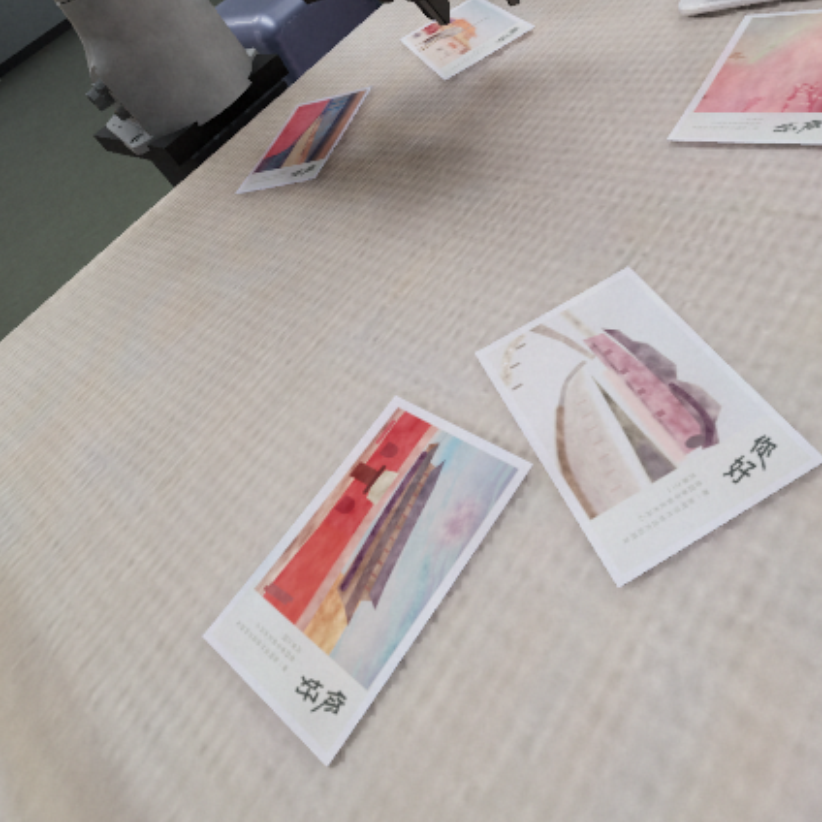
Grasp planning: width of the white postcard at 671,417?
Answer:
The white postcard at 671,417: about 90 millimetres.
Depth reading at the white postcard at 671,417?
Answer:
It's roughly 261 millimetres from the lens.
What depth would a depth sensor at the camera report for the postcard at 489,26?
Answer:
The camera is 580 millimetres from the postcard at 489,26.
